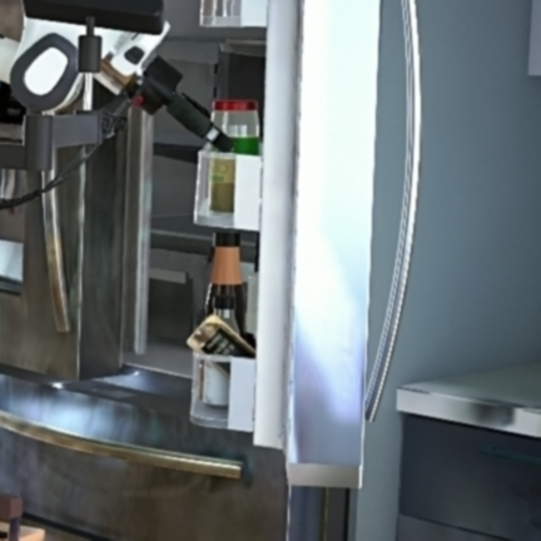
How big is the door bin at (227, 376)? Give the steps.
True span ≈ 9.7 cm
Edge pixels: (221, 428), (224, 357)
Apparent span = √((224 - 221)² + (428 - 357)²) = 71 px
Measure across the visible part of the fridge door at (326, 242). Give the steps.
True span ≈ 20.4 cm
Edge pixels: (259, 240), (414, 245)
Apparent span = √((414 - 259)² + (245 - 240)²) = 155 px
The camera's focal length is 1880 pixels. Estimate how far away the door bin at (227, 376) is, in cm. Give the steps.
Depth = focal length × true span / apparent span = 1880 × 9.7 / 71 = 256.8 cm
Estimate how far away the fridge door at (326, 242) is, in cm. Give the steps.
Depth = focal length × true span / apparent span = 1880 × 20.4 / 155 = 247.4 cm
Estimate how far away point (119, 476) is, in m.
3.145
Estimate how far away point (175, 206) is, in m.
3.910
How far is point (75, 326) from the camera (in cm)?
320.2
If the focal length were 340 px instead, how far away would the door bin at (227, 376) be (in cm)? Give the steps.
Depth = focal length × true span / apparent span = 340 × 9.7 / 71 = 46.5 cm
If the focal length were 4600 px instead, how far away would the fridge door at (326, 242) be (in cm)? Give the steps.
Depth = focal length × true span / apparent span = 4600 × 20.4 / 155 = 605.4 cm
